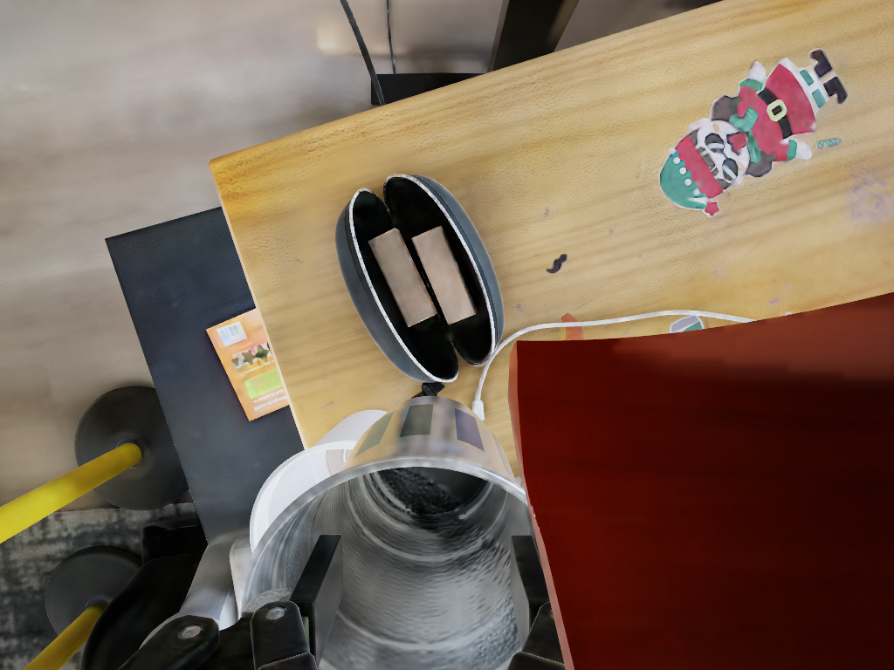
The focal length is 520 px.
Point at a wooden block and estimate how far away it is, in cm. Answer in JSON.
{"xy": [405, 270], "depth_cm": 41.2}
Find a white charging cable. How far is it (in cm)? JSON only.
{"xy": [477, 406], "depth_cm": 44.6}
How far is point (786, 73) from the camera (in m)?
0.424
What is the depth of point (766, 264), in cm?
44.2
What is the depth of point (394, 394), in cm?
45.3
